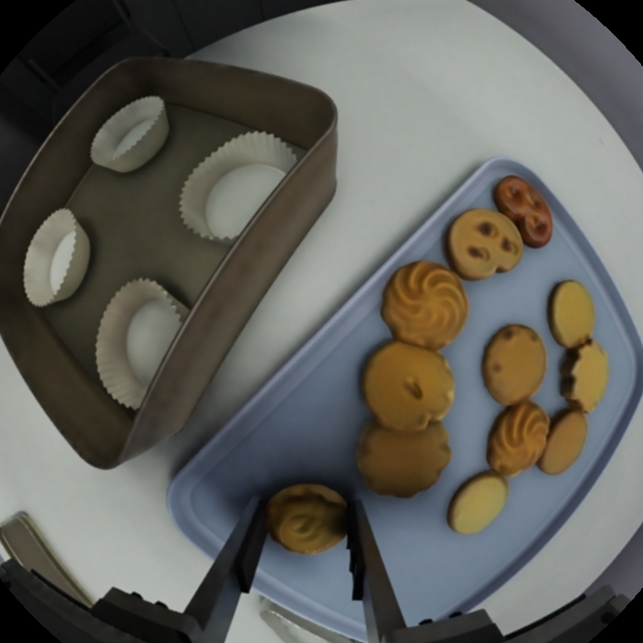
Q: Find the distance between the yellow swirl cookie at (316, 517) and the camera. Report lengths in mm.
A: Its depth is about 103 millimeters.
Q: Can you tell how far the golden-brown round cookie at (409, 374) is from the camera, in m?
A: Maybe 0.116 meters.
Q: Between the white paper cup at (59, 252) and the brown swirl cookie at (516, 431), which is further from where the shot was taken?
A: Probably the white paper cup.
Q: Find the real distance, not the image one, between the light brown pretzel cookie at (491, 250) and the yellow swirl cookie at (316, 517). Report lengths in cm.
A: That's roughly 15.2 centimeters.
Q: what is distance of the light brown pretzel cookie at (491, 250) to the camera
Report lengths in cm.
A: Around 12.3 centimeters.
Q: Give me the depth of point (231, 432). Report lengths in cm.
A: 12.2 centimeters, roughly.
